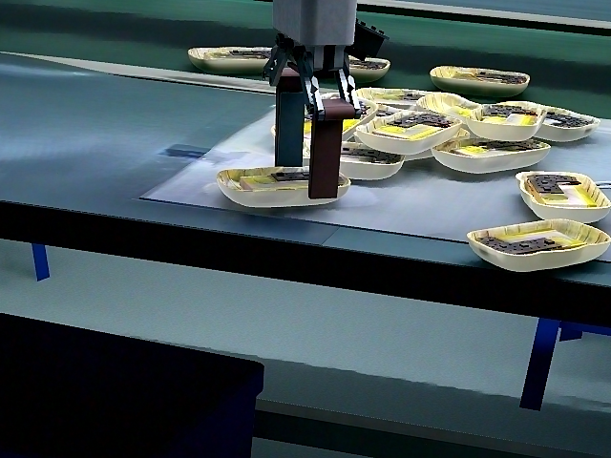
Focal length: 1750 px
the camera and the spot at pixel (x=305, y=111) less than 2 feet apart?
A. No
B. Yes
A
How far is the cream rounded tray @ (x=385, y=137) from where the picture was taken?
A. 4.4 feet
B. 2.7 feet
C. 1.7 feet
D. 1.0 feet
A
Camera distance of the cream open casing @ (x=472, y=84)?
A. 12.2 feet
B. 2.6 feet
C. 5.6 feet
C
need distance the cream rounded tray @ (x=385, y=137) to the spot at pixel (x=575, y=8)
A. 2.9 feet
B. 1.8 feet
A
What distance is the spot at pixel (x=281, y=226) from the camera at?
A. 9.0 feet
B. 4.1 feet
B
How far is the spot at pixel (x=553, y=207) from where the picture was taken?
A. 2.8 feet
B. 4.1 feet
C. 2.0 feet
B
